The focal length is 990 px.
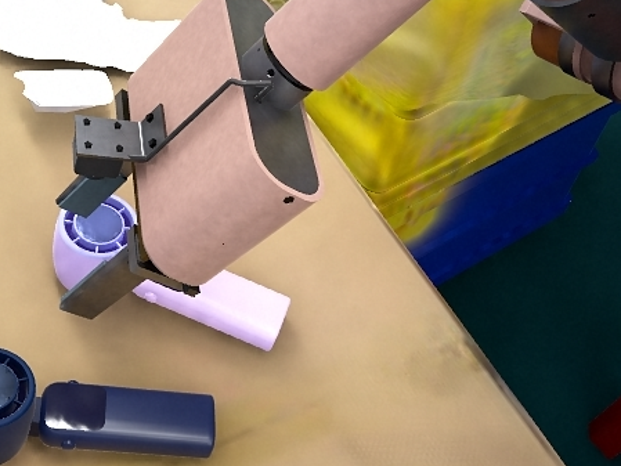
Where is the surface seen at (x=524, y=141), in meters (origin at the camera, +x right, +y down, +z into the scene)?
(0.296, -0.127, 1.397)

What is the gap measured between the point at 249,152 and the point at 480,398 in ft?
1.00

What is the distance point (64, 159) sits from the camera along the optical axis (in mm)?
738

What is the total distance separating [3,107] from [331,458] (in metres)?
0.38

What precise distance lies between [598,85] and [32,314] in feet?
1.39

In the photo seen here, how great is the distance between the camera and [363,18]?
44.0 cm

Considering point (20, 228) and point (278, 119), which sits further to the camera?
point (20, 228)

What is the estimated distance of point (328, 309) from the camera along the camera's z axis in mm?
691

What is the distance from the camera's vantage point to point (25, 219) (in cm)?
69.7

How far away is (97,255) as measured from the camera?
2.034 feet

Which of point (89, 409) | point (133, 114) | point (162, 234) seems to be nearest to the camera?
point (162, 234)

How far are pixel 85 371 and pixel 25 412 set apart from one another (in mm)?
84

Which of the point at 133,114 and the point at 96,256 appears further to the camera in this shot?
the point at 96,256

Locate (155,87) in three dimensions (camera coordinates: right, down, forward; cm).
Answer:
(-8.2, -7.7, 51.9)

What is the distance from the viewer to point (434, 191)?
1316 mm

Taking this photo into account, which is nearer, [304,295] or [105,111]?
[304,295]

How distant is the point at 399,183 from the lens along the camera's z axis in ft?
3.98

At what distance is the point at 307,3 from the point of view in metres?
0.45

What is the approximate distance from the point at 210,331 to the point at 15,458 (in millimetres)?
152

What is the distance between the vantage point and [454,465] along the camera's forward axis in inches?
24.87

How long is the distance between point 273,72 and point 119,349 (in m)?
0.26

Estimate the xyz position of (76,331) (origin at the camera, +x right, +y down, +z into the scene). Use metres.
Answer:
(-0.155, 0.065, 0.647)

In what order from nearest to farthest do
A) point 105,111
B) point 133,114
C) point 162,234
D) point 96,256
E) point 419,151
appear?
point 162,234 → point 133,114 → point 96,256 → point 105,111 → point 419,151
